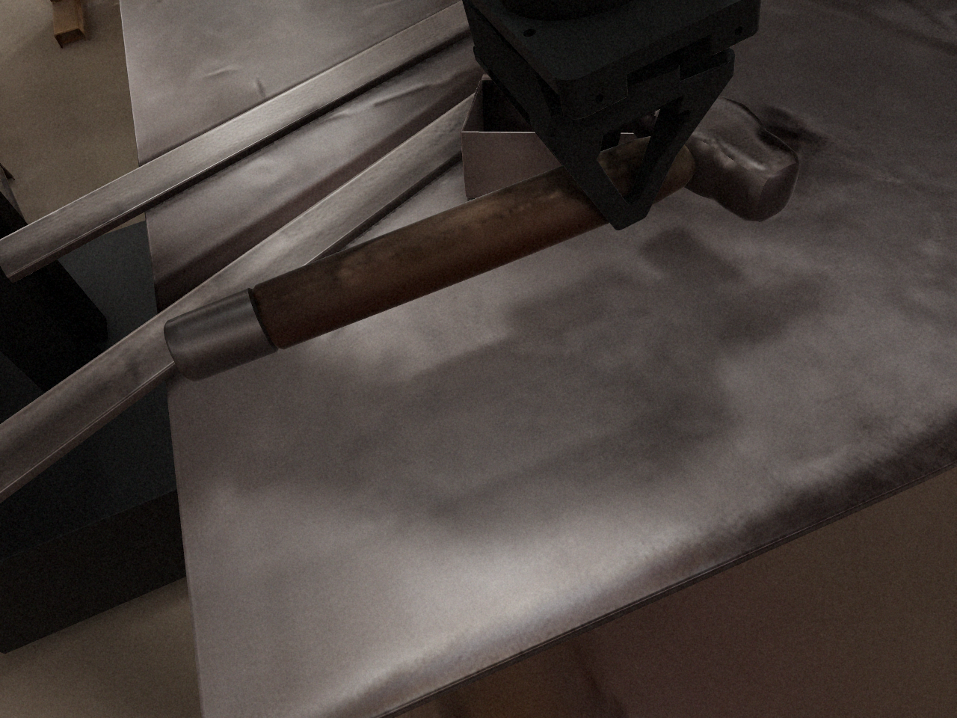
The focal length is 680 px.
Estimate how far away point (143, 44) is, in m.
0.599
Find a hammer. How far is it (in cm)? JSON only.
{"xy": [441, 245], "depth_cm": 26.8}
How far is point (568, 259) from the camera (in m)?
0.366
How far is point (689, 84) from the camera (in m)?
0.220
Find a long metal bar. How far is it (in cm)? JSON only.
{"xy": [140, 191], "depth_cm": 44.4}
